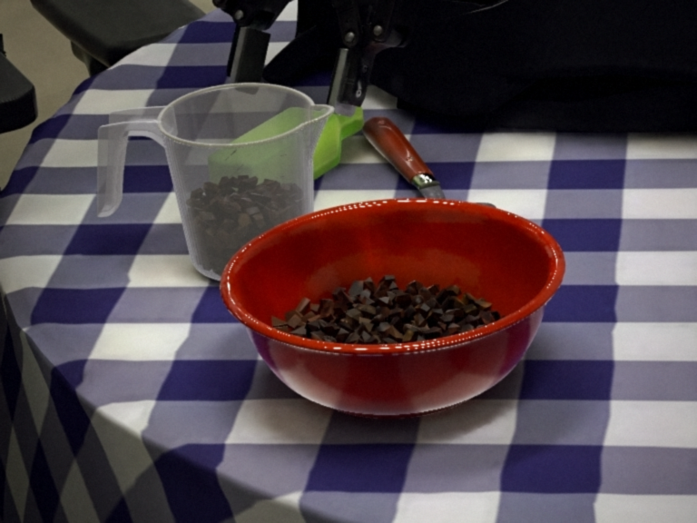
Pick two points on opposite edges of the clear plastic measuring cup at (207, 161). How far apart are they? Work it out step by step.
Physical size ≈ 9.4 cm
Edges: (189, 253), (223, 84)
Size in the image = √((223 - 189)² + (253 - 84)²) = 172 px
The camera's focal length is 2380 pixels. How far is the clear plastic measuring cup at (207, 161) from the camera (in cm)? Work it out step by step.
Depth = focal length × physical size / size in the image = 2380 × 9.4 / 172 = 130.1 cm
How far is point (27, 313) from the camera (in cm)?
124.6
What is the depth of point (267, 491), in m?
1.067
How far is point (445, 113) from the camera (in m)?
1.414
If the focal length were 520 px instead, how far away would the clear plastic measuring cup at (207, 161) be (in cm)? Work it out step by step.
Depth = focal length × physical size / size in the image = 520 × 9.4 / 172 = 28.4 cm
